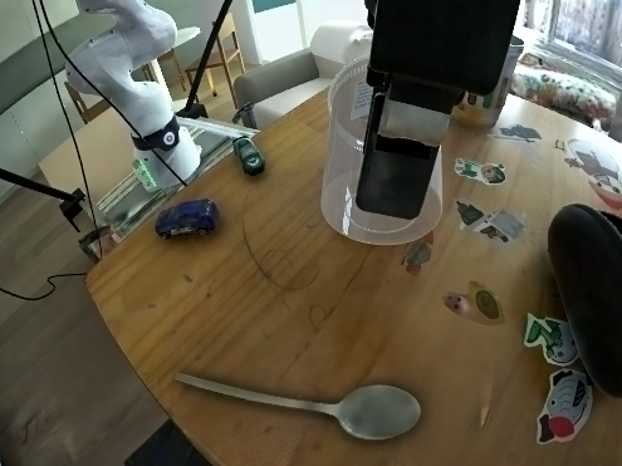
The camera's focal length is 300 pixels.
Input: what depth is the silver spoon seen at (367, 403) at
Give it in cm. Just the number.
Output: 16.4
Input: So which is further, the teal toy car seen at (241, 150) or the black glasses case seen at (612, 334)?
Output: teal toy car
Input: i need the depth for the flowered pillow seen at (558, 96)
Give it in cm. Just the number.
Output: 88.8
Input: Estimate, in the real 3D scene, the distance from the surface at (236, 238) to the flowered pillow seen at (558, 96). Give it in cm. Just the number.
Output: 142.9
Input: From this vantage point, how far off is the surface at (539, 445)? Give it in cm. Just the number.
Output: 12.1
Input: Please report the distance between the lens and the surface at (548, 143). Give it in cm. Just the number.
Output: 30.2
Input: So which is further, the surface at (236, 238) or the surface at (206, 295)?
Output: surface at (236, 238)
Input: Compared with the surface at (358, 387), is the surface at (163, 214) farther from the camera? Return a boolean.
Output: true
